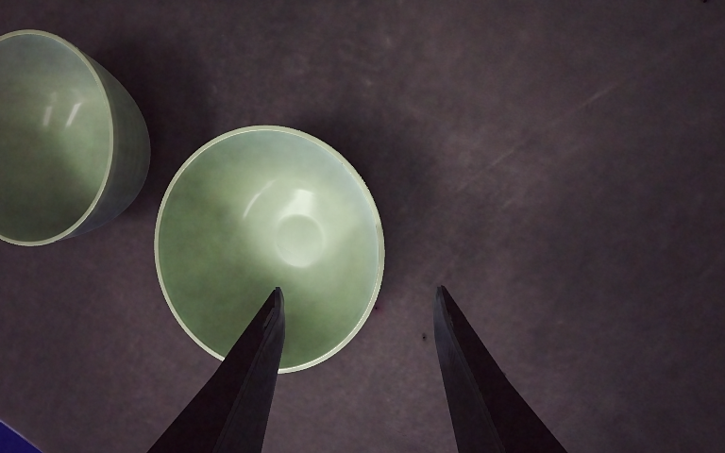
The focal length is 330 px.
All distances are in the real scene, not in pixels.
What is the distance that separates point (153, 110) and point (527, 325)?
0.998 feet

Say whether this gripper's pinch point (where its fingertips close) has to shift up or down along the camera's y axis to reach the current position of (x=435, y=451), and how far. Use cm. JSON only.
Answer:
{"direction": "down", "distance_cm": 12.4}

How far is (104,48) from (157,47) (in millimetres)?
48

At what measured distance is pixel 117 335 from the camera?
266 millimetres

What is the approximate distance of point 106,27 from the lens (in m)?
0.257

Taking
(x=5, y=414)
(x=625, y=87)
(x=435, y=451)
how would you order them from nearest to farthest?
(x=625, y=87) < (x=435, y=451) < (x=5, y=414)

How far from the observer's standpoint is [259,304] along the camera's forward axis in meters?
0.224

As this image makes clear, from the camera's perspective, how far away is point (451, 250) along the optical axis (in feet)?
0.696

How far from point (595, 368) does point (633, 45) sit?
0.189m

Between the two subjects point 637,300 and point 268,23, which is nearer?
point 637,300

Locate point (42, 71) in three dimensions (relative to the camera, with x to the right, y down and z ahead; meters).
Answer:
(-0.225, -0.109, 0.232)

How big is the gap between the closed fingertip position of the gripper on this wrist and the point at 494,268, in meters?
0.119

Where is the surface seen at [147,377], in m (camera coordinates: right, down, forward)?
(-0.170, 0.120, 0.261)

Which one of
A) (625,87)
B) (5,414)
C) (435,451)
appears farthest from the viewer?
(5,414)

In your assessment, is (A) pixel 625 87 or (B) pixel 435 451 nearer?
(A) pixel 625 87

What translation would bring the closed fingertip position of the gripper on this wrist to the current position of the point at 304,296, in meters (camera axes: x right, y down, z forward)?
(-0.038, 0.023, 0.102)

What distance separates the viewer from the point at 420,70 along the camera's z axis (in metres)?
0.212

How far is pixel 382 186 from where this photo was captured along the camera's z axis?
0.219 m

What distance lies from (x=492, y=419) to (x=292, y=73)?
22.8 centimetres

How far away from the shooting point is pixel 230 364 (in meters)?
0.093

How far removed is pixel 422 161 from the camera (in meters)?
0.214

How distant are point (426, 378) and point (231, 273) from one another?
148mm

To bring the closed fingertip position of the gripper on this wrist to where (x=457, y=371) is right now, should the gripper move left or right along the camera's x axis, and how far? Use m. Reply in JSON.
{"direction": "right", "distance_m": 0.029}

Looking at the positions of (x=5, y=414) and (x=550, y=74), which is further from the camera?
(x=5, y=414)

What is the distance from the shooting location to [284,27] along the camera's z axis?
22.9cm

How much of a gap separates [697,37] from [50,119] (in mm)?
430

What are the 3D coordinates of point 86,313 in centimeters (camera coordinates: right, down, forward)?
(-22.6, 7.1, 27.1)
